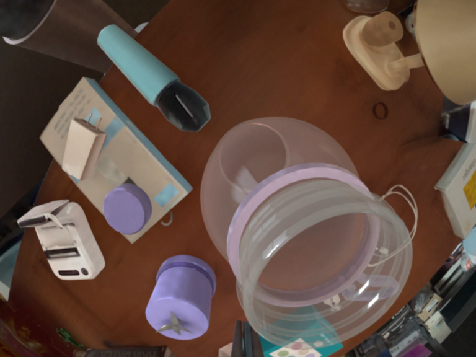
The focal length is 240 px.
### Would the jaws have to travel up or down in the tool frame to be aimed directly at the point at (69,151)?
up

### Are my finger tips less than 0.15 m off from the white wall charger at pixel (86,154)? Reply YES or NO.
NO

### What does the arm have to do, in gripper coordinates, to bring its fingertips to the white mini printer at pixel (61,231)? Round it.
left 0.22 m, up 0.04 m, forward 0.09 m

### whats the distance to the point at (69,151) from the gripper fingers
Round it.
0.22 m

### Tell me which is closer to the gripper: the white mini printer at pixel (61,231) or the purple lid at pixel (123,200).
the purple lid

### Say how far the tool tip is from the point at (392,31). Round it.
0.30 m

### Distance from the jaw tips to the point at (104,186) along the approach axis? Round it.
0.09 m

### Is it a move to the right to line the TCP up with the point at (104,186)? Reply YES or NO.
NO

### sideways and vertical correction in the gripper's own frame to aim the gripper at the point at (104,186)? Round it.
left 0.15 m, up 0.10 m

